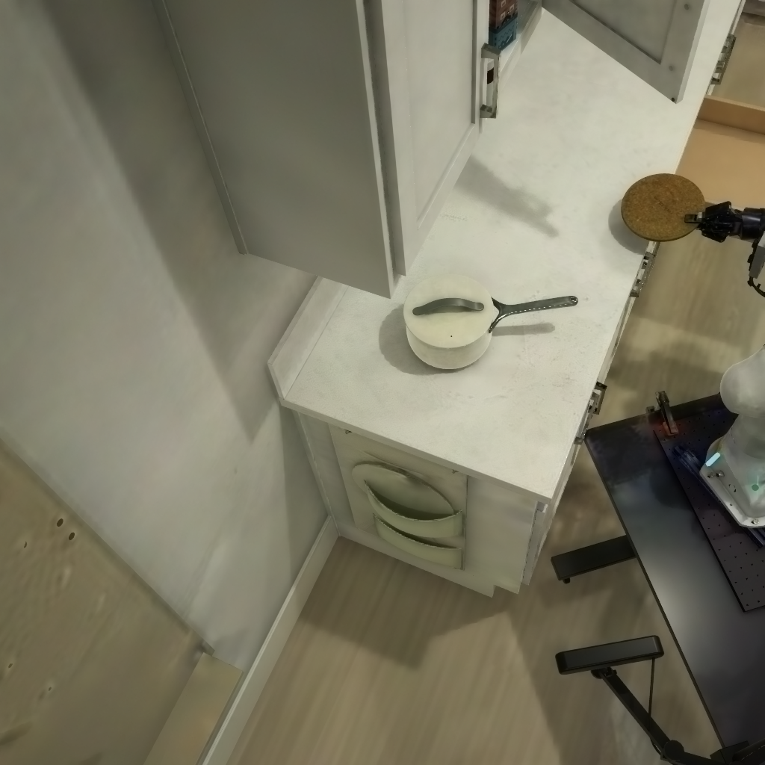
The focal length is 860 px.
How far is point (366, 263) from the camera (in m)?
1.439
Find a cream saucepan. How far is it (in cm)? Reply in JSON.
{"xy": [463, 352], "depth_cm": 191.1}
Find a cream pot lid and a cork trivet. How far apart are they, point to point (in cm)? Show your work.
Cream pot lid: pixel (465, 305), depth ≈ 190.7 cm
Cork trivet: pixel (649, 206), depth ≈ 207.7 cm
Offset in the image plane ≈ 52.3 cm
Depth offset = 207.7 - 190.7 = 17.0 cm
Total distance = sqrt(offset in the image plane^2 + depth offset^2) = sqrt(52.3^2 + 17.0^2) = 55.0 cm
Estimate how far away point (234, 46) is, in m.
1.144
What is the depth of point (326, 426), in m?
2.086
